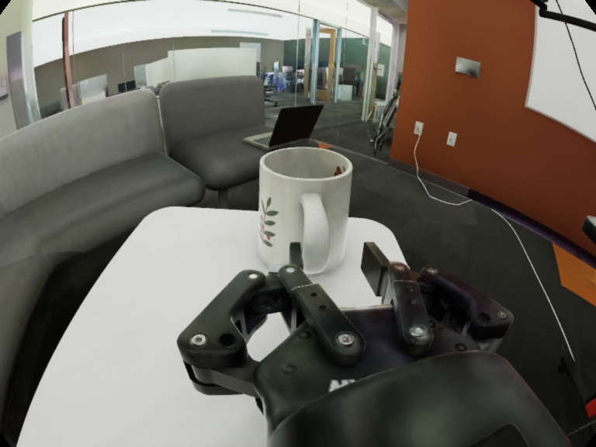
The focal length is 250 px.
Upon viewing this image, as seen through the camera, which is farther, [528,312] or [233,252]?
[528,312]

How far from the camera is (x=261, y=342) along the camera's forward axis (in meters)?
0.186

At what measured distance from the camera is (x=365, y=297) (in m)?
0.230

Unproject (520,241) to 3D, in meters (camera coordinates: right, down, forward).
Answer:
(1.640, 0.135, 1.334)

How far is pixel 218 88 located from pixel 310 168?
1.334 m

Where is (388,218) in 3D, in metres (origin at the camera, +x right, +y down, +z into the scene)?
(0.572, -0.032, 1.516)

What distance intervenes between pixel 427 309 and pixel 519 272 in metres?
1.628

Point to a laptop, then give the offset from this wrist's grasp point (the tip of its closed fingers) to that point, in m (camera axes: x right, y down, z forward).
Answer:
[287,131], offset (-0.071, -0.443, 0.924)

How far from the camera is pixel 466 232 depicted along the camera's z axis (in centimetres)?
142.0

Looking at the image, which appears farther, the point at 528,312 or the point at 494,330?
the point at 528,312

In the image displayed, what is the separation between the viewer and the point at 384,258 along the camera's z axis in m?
0.142

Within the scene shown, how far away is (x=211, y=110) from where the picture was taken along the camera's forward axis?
1.313 m

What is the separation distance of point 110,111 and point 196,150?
1.626ft

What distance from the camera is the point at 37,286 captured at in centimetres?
41.8

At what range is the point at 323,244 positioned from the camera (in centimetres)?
17.3

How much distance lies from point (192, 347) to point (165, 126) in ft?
4.720

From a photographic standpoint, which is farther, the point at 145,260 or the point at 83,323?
the point at 145,260

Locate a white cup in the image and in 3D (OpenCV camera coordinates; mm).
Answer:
(322, 188), at (20, -28, 200)

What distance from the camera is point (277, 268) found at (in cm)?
13.6
